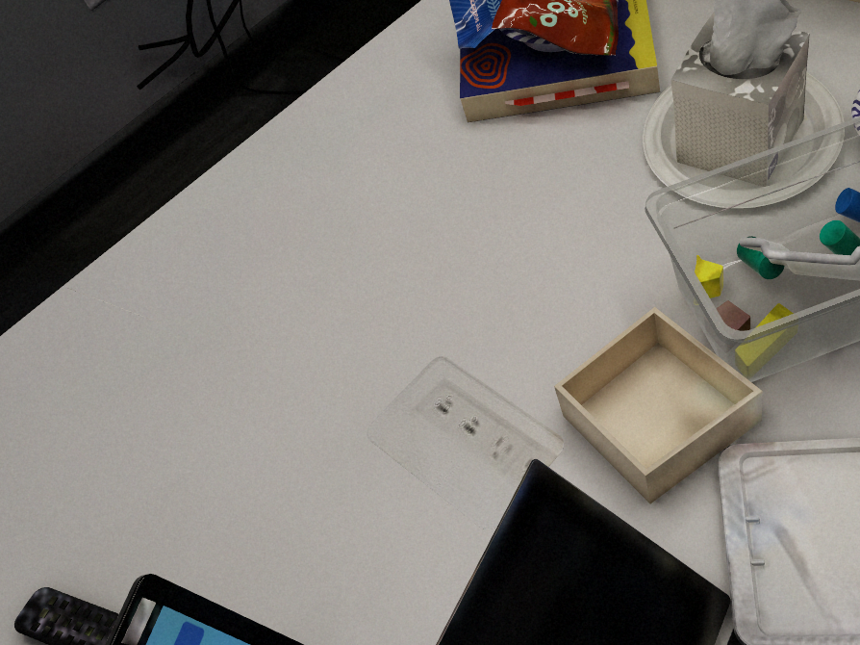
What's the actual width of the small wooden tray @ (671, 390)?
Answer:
About 14.4 centimeters.
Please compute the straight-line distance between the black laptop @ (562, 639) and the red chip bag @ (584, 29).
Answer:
About 69.5 centimeters.
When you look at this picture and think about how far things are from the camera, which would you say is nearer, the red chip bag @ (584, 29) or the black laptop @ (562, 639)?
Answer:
The black laptop.
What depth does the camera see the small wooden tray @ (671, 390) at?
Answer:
About 103.8 centimeters.
